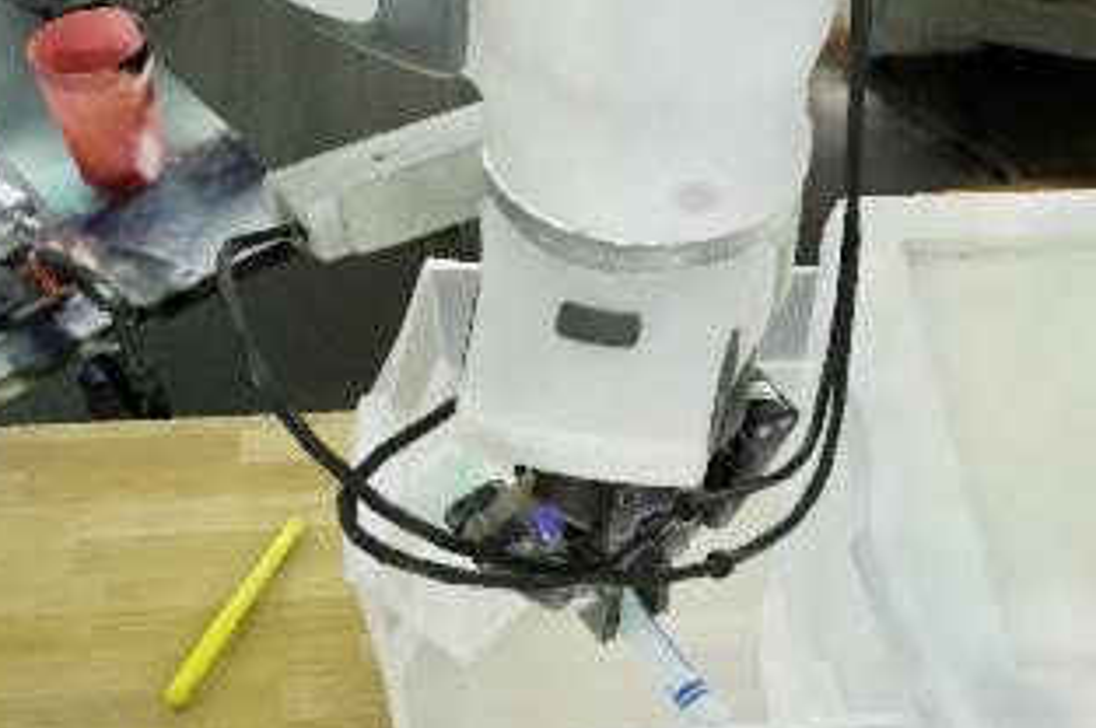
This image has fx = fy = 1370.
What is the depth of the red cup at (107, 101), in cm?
94.7
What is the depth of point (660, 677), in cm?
51.8
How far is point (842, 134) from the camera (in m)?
2.313
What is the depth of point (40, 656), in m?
0.789
